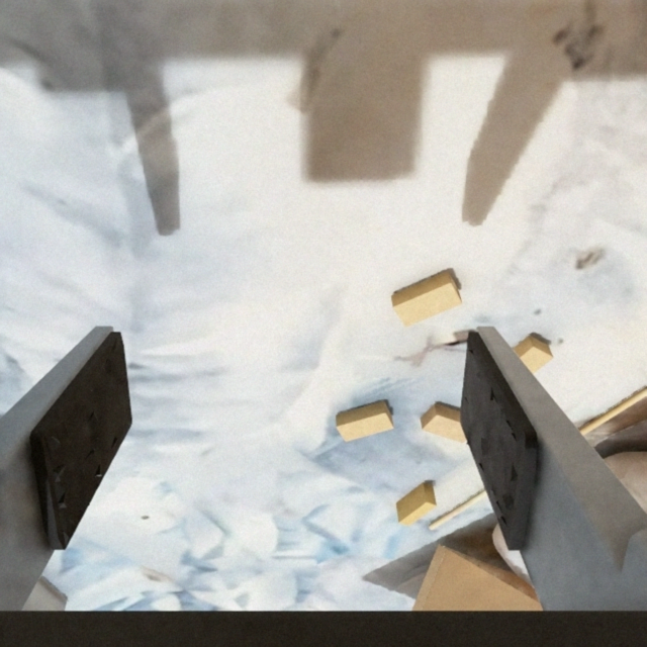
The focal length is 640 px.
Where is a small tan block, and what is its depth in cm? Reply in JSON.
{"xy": [410, 506], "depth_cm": 27.8}
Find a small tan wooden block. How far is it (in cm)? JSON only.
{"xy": [426, 304], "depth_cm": 19.9}
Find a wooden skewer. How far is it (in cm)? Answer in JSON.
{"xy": [624, 404], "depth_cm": 24.4}
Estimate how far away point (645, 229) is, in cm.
19.1
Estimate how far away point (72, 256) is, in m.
0.189
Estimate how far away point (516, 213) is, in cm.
18.5
